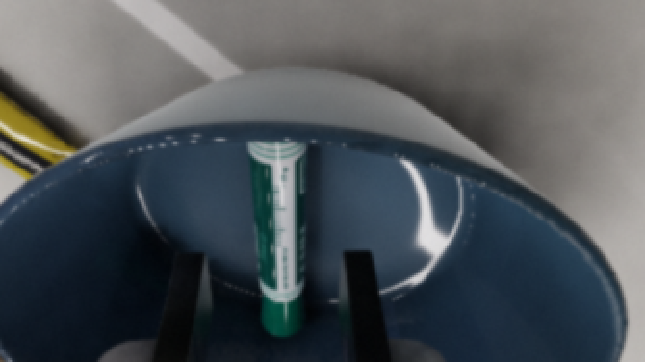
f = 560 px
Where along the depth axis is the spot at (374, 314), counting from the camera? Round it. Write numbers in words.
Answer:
Twelve centimetres
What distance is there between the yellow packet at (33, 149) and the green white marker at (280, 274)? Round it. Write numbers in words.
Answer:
Nine centimetres
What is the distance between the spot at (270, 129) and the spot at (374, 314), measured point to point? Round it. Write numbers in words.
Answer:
Five centimetres
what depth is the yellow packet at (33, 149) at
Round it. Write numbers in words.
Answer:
Eighteen centimetres
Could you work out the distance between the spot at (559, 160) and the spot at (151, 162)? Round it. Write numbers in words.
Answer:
Fourteen centimetres
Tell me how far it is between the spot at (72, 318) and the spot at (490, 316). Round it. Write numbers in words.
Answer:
Fifteen centimetres
